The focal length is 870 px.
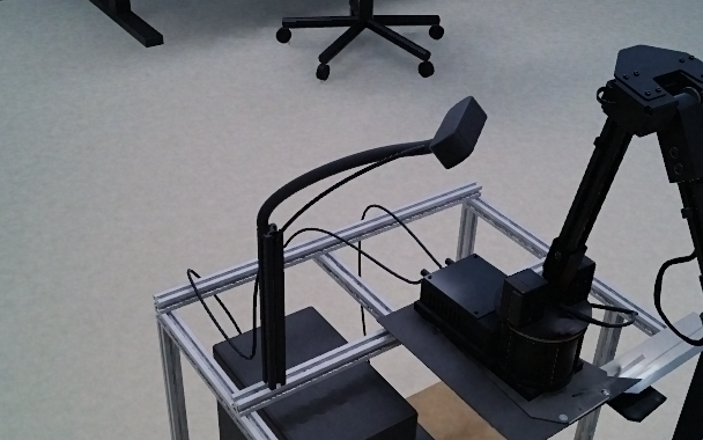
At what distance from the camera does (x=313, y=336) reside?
117.8 centimetres

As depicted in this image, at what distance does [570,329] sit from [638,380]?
5.36 inches

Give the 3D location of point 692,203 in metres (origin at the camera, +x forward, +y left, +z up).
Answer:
(0.717, -0.283, 0.014)

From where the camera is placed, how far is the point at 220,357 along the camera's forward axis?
1144 millimetres

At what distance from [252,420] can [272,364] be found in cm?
7.2

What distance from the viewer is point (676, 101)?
68.0cm

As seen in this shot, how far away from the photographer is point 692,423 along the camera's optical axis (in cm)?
125.3

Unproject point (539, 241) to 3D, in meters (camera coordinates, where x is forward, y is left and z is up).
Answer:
(1.268, -0.276, -0.031)

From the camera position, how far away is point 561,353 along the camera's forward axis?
0.91 m

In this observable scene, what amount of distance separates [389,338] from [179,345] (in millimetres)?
259

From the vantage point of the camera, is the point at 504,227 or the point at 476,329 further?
the point at 504,227

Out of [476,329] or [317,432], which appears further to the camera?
[317,432]

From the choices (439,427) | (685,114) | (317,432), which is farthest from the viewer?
(439,427)

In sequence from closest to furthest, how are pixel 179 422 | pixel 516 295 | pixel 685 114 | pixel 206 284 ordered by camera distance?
pixel 685 114
pixel 516 295
pixel 206 284
pixel 179 422

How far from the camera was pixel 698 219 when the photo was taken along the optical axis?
717 mm

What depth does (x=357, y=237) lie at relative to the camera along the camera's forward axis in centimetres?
124.3

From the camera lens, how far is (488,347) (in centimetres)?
95.9

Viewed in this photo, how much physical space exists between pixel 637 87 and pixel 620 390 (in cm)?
40.6

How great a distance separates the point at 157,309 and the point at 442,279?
368mm

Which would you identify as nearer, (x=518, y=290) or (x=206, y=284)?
(x=518, y=290)

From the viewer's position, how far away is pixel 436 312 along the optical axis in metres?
1.02

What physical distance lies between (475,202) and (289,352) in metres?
0.40

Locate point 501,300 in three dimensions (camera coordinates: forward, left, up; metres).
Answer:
(0.903, -0.156, -0.084)
